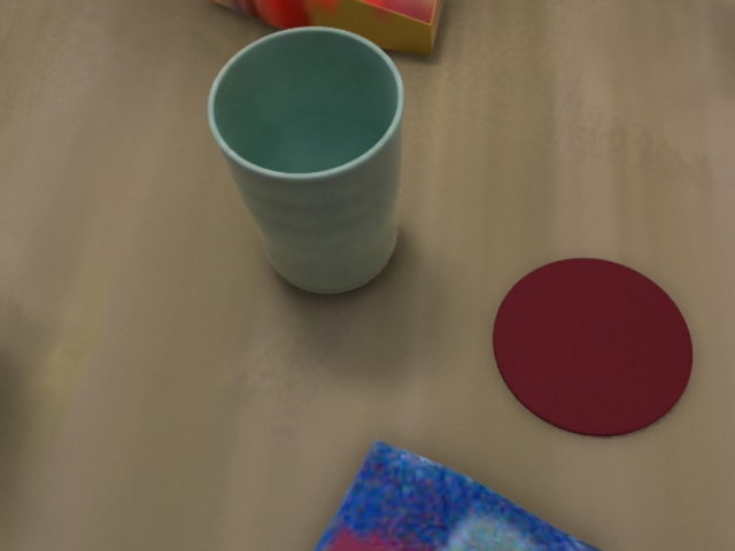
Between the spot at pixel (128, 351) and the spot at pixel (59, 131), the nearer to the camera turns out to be the spot at pixel (128, 351).
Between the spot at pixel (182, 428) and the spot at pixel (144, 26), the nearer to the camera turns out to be the spot at pixel (182, 428).
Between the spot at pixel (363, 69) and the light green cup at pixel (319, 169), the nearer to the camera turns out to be the spot at pixel (363, 69).
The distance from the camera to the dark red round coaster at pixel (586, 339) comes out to 40.9 centimeters.
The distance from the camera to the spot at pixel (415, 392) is 40.4 centimeters.
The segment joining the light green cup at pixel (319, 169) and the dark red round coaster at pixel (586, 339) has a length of 15.7 centimeters.
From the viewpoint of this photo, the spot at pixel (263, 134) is 40.7 centimeters away.
